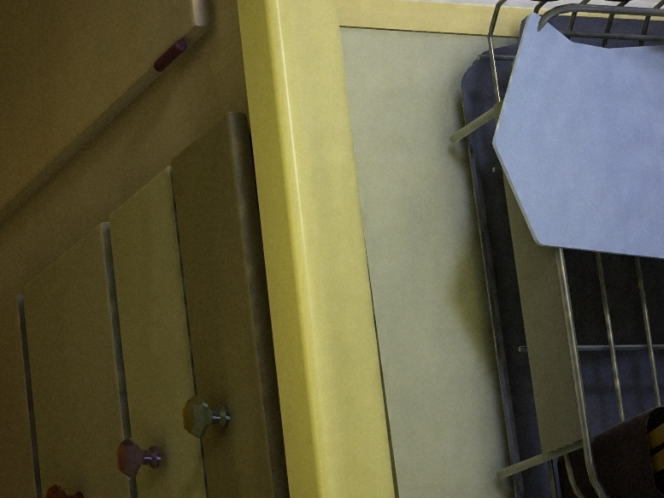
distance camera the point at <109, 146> 1.99 m
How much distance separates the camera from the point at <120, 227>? 1.91 m
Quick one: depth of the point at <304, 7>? 1.66 m
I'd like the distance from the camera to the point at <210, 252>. 1.74 m
